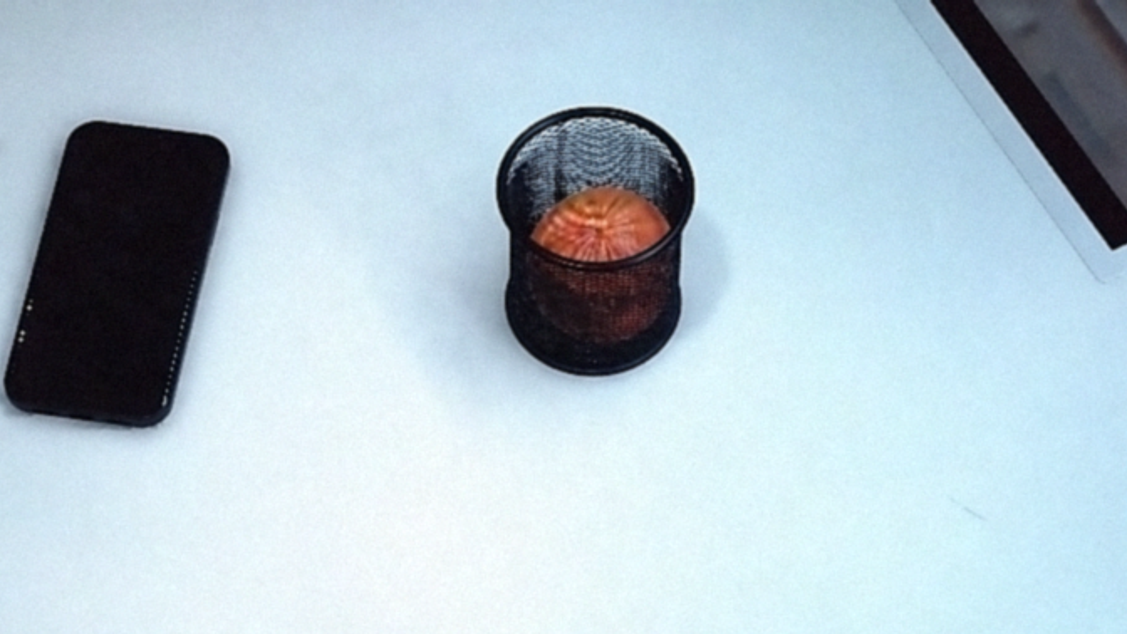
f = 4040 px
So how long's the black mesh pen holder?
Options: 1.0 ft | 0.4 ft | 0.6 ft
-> 0.4 ft
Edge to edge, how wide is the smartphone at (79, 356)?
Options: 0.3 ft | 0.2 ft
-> 0.3 ft
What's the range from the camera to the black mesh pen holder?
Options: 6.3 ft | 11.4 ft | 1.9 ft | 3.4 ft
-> 6.3 ft
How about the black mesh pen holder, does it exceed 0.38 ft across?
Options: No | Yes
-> No
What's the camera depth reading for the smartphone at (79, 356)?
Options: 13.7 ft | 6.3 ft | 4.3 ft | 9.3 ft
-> 6.3 ft
